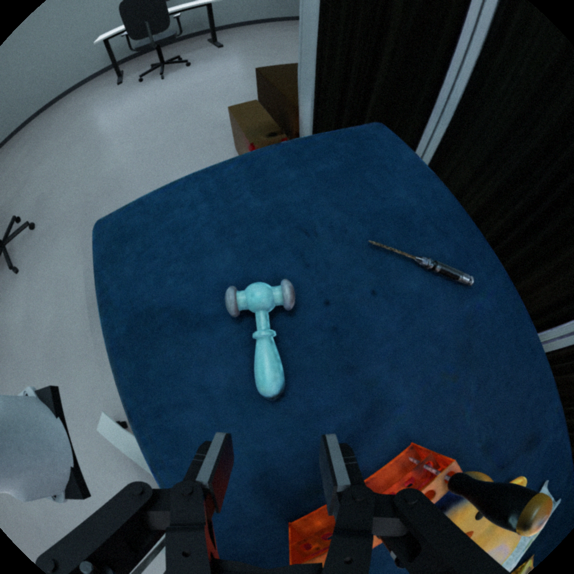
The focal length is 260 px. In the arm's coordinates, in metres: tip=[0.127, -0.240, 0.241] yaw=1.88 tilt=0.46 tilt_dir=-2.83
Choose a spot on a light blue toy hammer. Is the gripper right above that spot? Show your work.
Light blue toy hammer: at (269, 360)
Spot straight below the gripper: (281, 414)
Offset right in the image ≈ -0.012 m
Offset up in the image ≈ 0.057 m
Image right, in the arm's axes = (cos(yaw), sin(yaw)) = (cos(1.88), sin(1.88)) = (-0.304, 0.953)
Image up, in the arm's axes = (-sin(yaw), cos(yaw)) = (-0.953, -0.304)
Move = offset right × image right + offset up × image up = -0.012 × (-0.304, 0.953) + 0.057 × (-0.953, -0.304) = (-0.051, -0.029) m
New position = tip + move = (0.127, -0.240) + (-0.051, -0.029) = (0.076, -0.269) m
Length of the move = √((-0.051)² + (-0.029)²) = 0.059 m
Lined up (within 0.02 m)? 0.059 ≥ 0.02, so no
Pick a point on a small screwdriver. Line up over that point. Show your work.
Small screwdriver: at (437, 264)
Spot straight below the gripper: (281, 414)
Offset right in the image ≈ 0.207 m
Offset up in the image ≈ 0.174 m
Image right, in the arm's axes = (cos(yaw), sin(yaw)) = (cos(1.88), sin(1.88)) = (-0.304, 0.953)
Image up, in the arm's axes = (-sin(yaw), cos(yaw)) = (-0.953, -0.304)
Move = offset right × image right + offset up × image up = 0.207 × (-0.304, 0.953) + 0.174 × (-0.953, -0.304) = (-0.229, 0.144) m
New position = tip + move = (0.127, -0.240) + (-0.229, 0.144) = (-0.102, -0.096) m
Length of the move = √((-0.229)² + 0.144²) = 0.271 m
Lined up before the move (within 0.02 m)? 0.271 ≥ 0.02, so no
